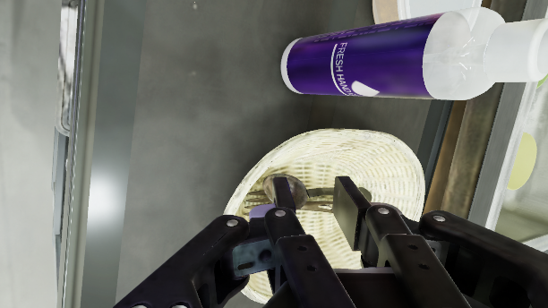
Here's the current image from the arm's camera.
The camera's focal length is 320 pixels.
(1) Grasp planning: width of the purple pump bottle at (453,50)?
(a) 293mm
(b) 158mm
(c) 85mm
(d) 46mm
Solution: d
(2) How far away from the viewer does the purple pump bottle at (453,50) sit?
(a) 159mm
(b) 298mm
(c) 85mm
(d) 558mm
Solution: a
